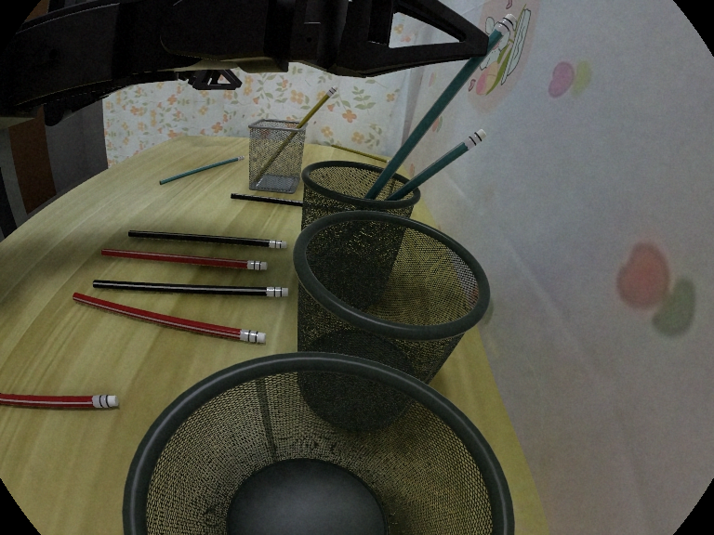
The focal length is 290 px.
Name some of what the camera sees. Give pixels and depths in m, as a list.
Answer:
- round mesh holder (270, 509): 0.098 m
- teal pencil (460, 77): 0.137 m
- black pencil (112, 284): 0.180 m
- grey square mesh pen holder (266, 187): 0.380 m

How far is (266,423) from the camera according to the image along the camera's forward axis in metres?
0.088

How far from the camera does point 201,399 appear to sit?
5.6 cm

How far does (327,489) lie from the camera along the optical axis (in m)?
0.113

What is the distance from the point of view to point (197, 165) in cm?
44.2

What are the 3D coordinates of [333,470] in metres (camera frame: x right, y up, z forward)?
(-0.012, -0.106, 0.122)

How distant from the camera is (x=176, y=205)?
1.029ft

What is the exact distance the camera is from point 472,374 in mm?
191

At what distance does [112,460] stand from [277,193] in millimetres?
364

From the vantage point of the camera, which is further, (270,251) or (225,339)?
(270,251)

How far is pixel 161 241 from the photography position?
249 mm

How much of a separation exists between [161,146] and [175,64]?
1.868ft

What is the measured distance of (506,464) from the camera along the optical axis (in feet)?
0.433

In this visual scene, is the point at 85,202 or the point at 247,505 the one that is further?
the point at 85,202

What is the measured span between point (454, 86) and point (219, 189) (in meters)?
0.342

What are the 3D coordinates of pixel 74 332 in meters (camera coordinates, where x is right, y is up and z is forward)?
(-0.217, -0.050, 0.139)

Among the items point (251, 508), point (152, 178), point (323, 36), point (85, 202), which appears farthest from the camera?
point (152, 178)

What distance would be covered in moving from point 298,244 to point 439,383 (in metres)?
0.138
